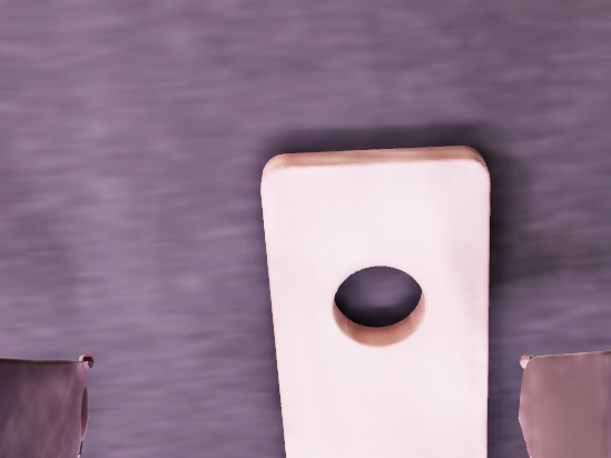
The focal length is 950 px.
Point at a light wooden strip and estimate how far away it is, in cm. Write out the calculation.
Location: (344, 435)
Edge pixels: (277, 357), (488, 357)
Apparent size = 488 - 277 = 211 px
Actual size ~ 2.9 cm
Distance from the camera = focal length * actual size / apparent size = 950 * 2.9 / 211 = 13.1 cm
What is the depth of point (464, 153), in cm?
12.0
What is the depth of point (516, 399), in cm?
14.0
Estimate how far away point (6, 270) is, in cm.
13.0
